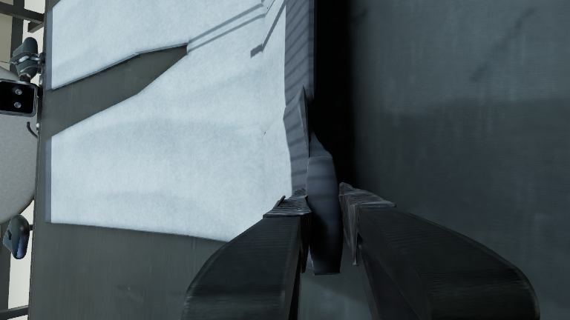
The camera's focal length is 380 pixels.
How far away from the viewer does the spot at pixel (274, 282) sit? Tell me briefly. 7.4 cm or so.
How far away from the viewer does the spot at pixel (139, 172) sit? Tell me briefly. 34.2 cm or so.
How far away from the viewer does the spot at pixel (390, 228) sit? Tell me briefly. 9.7 cm or so.
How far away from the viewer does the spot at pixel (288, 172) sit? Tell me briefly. 18.6 cm or so.
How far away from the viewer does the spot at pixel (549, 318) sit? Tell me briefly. 14.5 cm or so.
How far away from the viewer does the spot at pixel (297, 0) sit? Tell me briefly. 18.6 cm or so.
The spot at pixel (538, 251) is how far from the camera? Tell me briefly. It's about 14.8 cm away.
